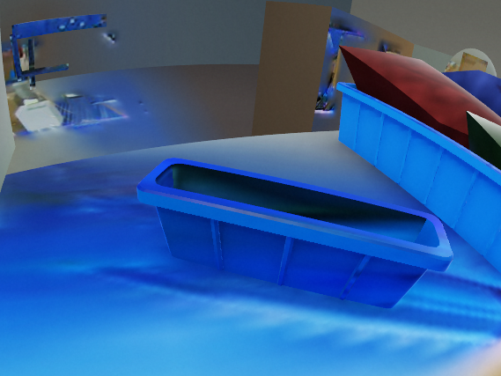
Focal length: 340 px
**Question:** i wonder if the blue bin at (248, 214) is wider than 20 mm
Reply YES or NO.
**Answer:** YES

